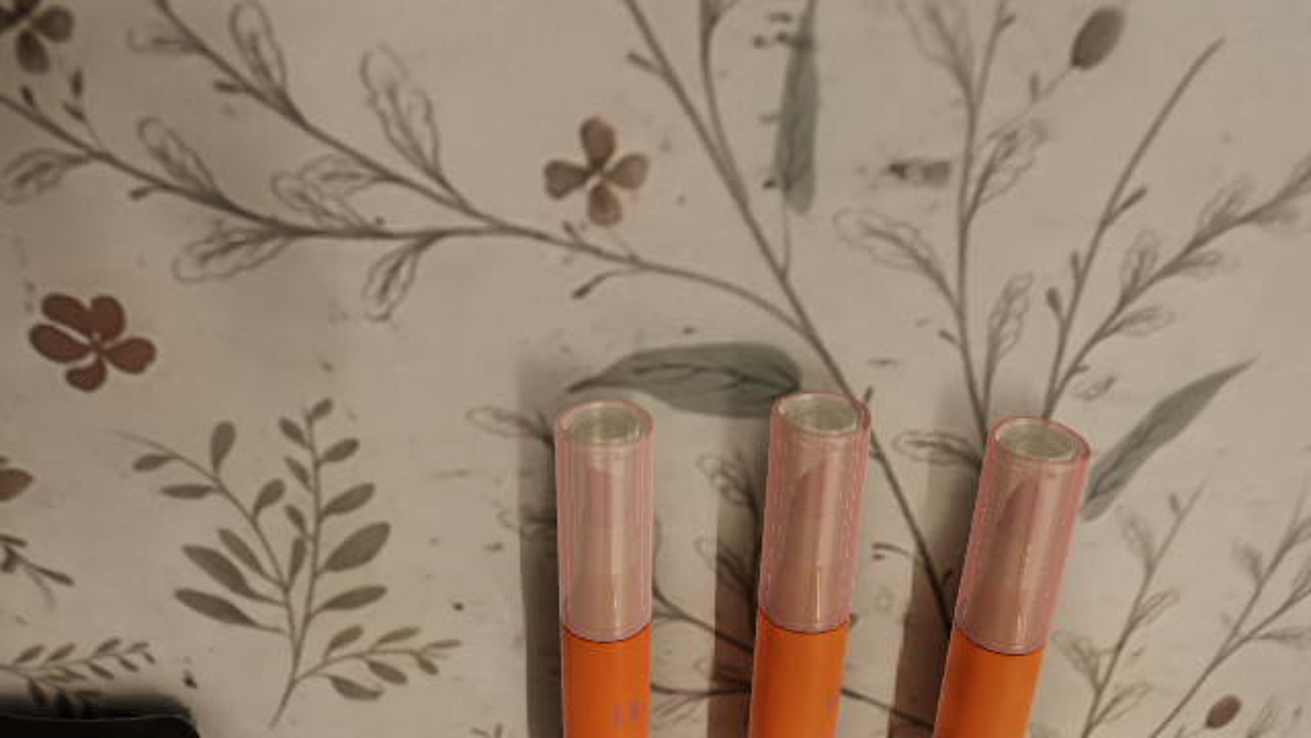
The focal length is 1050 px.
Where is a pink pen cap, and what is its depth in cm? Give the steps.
Location: (1025, 585)
Edges: (991, 649), (1045, 418)
Apparent span = sqrt((1045 - 991)^2 + (649 - 418)^2) = 237 px
Physical span ≈ 3.8 cm
Distance = focal length * physical span / apparent span = 1050 * 3.8 / 237 = 16.8 cm
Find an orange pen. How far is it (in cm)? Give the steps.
Location: (785, 683)
Edges: (754, 670), (841, 681)
Apparent span = sqrt((841 - 754)^2 + (681 - 670)^2) = 88 px
Physical span ≈ 1.4 cm
Distance = focal length * physical span / apparent span = 1050 * 1.4 / 88 = 16.7 cm
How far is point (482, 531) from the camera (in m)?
0.172
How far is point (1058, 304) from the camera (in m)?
0.156
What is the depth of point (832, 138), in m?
0.144
